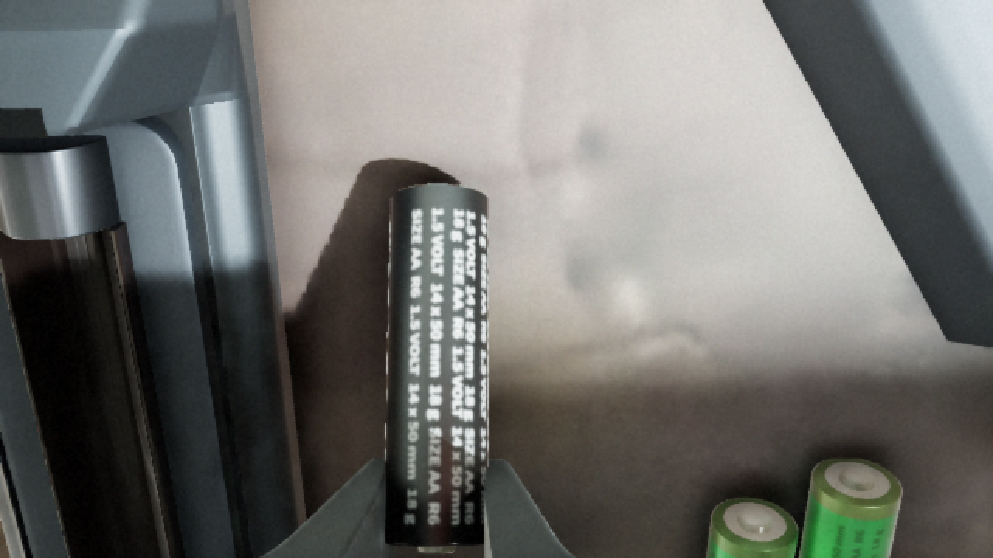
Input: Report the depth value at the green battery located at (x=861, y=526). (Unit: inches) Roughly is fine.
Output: 6 inches.
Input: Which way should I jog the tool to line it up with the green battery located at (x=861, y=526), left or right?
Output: Looks like right.
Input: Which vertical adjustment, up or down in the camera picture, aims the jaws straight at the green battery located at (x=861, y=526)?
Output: I'd say down.
